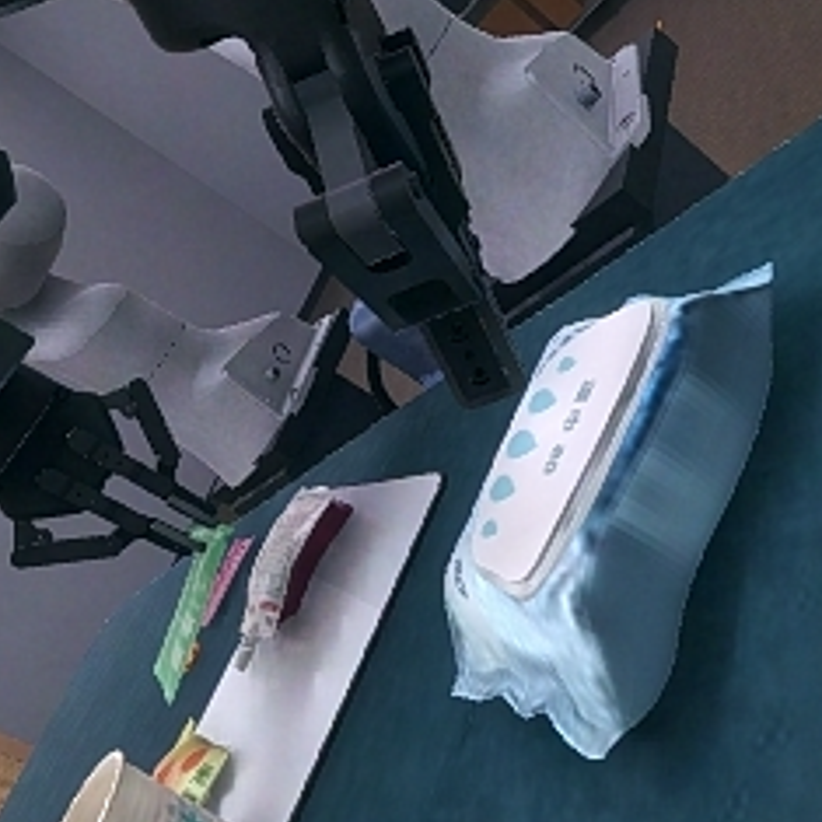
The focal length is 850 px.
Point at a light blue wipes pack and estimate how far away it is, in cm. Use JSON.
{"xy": [624, 473], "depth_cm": 29.4}
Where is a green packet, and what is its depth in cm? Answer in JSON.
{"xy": [166, 673], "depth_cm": 52.6}
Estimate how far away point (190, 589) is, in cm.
54.2
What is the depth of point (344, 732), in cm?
45.4
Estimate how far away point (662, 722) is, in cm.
28.5
